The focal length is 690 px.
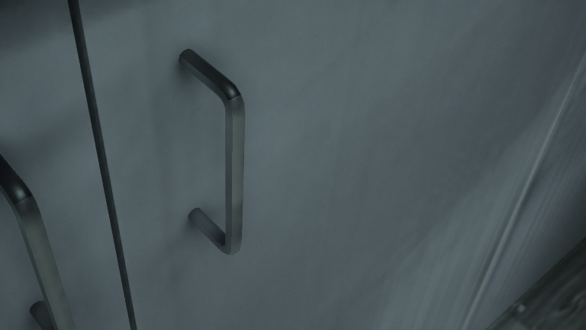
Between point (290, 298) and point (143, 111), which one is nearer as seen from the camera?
point (143, 111)

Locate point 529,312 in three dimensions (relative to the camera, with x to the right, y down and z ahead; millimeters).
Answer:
(383, 237, 1111)

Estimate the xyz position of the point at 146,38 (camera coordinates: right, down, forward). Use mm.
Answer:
(-54, -47, 255)

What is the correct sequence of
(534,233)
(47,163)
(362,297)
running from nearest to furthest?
(47,163) < (362,297) < (534,233)

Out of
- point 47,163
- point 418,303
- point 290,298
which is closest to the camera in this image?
point 47,163

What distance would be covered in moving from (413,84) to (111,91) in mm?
220

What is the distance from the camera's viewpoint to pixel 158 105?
0.916 ft

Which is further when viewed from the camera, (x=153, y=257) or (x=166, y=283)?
(x=166, y=283)

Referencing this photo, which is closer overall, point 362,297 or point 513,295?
point 362,297

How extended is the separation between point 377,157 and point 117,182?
0.672 ft

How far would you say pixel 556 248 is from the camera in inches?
42.83

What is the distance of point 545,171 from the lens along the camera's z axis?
768 mm

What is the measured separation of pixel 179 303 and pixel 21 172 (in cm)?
15.5

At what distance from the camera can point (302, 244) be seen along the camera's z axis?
445mm

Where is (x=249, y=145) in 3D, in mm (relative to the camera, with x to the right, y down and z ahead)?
(-21, -10, 340)

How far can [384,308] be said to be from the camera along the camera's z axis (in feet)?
2.115

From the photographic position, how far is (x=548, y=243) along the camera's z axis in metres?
1.020

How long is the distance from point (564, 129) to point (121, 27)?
0.591 meters

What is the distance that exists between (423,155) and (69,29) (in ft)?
1.051

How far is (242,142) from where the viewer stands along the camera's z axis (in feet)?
0.886

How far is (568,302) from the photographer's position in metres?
1.130

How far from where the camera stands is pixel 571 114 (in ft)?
2.328

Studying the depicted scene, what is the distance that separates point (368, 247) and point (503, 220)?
0.957 feet
